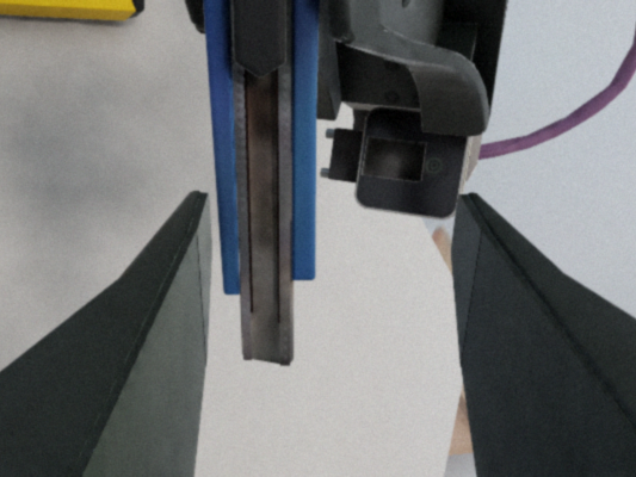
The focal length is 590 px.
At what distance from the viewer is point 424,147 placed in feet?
0.791

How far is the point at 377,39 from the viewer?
0.106 m

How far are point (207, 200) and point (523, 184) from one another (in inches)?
51.65

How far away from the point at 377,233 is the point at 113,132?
29.4cm

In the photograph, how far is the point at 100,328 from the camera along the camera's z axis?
0.203 feet

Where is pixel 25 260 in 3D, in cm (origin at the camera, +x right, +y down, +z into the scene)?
(-13.1, 1.0, 26.0)

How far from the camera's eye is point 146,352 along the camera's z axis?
0.061 meters

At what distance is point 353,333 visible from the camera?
0.469m

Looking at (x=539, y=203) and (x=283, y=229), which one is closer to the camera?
(x=283, y=229)

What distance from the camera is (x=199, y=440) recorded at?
31.0cm

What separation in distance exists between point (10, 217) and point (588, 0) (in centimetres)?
113.8

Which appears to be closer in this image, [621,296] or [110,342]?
[110,342]

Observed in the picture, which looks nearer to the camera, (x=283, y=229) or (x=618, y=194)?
(x=283, y=229)

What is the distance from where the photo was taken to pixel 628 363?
0.058 meters

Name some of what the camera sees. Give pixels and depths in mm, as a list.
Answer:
- blue utility knife [248,39]: 91 mm

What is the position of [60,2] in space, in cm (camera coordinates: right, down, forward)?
(-13.4, -12.2, 30.0)

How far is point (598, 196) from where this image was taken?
1.273 metres

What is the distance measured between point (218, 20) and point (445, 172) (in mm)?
150
